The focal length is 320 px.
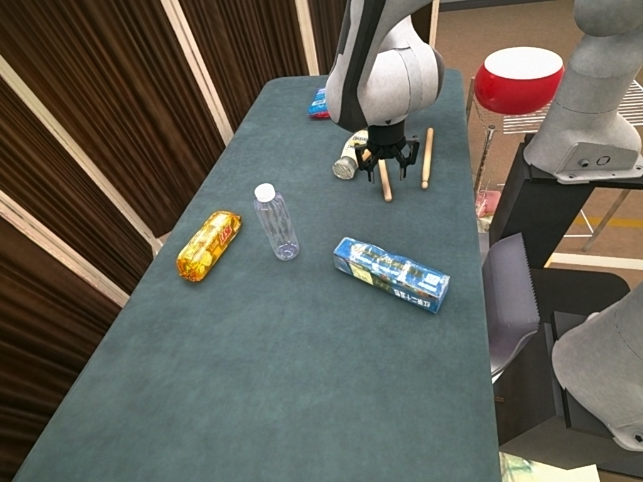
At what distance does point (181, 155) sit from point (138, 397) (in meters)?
1.008

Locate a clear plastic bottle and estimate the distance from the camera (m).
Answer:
(279,213), 0.589 m

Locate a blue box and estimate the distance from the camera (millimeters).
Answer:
(389, 274), 572 millimeters

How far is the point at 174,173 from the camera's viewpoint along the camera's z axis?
1348mm

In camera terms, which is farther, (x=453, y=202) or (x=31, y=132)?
(x=31, y=132)

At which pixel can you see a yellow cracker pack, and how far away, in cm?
(221, 221), 73.1 cm

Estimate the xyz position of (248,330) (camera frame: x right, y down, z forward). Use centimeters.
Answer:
(-13.5, 16.6, 60.4)

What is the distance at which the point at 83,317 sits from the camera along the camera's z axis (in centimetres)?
84.6

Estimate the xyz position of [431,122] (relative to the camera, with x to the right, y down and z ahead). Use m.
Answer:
(0.316, -0.339, 0.930)

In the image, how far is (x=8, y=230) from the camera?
0.676 meters

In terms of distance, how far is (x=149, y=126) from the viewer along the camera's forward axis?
1187 millimetres

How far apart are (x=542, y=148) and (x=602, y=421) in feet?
1.765

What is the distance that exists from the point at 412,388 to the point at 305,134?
0.764 meters

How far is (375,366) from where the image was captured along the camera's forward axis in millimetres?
527

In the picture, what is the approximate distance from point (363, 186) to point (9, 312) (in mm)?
822

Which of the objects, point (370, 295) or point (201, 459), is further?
point (370, 295)

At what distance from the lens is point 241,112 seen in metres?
1.339

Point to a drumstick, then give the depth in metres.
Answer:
(424, 178), 0.769 metres

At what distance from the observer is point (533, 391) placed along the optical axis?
0.540 meters

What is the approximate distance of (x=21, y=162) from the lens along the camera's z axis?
0.807 meters

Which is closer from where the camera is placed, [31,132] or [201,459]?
[201,459]
